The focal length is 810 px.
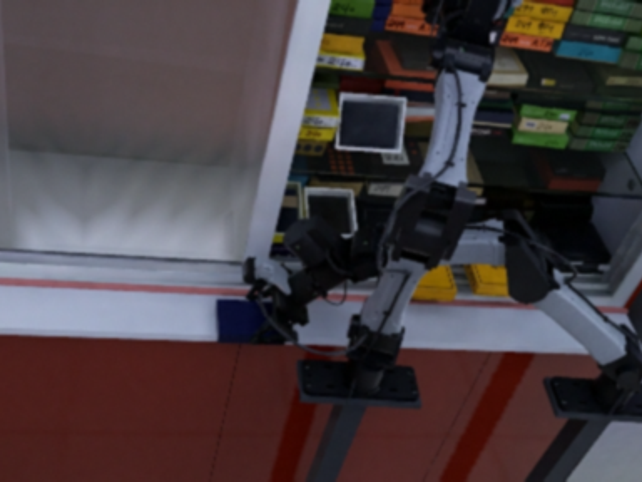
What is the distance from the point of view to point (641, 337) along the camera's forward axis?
1.640 meters

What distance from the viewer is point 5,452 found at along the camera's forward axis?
156.4 centimetres

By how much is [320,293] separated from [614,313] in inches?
26.92

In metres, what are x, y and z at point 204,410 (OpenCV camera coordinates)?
(-0.225, 0.329, 1.566)

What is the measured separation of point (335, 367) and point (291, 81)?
19.49 inches

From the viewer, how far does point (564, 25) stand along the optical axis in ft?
4.762

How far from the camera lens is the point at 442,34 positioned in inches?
46.28

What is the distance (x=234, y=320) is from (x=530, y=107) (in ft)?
2.291

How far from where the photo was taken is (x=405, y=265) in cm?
115.0

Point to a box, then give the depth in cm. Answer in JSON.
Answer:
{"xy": [534, 24], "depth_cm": 144.1}

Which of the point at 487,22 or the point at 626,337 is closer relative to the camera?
the point at 487,22

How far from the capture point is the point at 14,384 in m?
1.434

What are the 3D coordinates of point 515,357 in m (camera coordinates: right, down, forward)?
(0.378, 0.226, 1.594)

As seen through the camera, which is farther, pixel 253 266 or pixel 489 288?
pixel 489 288

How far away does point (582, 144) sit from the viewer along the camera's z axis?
5.419 ft

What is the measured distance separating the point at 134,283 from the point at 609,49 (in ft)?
3.126

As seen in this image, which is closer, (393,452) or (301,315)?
(301,315)

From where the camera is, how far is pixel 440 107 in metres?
1.116
